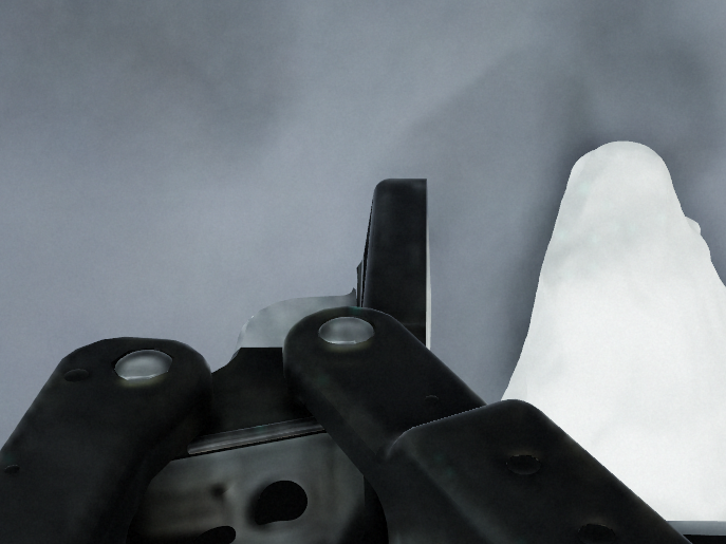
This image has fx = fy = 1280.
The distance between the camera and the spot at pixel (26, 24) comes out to 18.9 centimetres.
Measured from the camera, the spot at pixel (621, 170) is 17.0 centimetres away.
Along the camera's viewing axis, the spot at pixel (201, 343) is 21.2 centimetres out.
